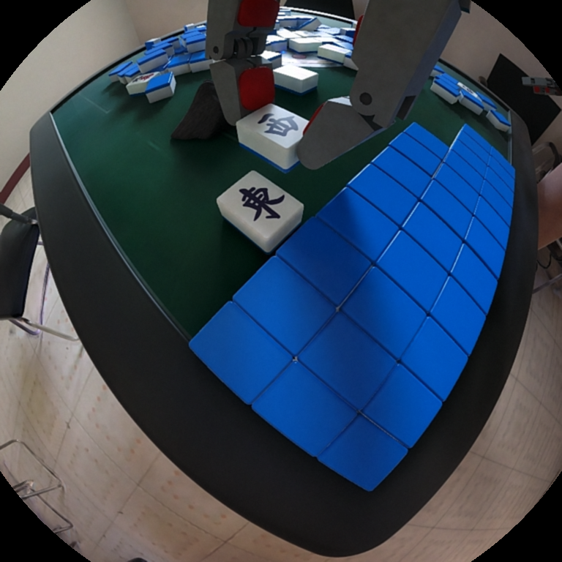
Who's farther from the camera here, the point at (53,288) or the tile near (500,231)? The point at (53,288)
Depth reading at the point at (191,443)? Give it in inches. 4.2 inches
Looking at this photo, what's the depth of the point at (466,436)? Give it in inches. 4.2 inches
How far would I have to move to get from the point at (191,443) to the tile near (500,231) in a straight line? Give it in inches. 11.2 inches
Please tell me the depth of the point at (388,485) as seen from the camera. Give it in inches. 3.8 inches
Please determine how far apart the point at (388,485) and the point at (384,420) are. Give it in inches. 2.3 inches
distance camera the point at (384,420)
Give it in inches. 4.0 inches
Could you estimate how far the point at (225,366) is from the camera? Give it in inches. 4.3 inches
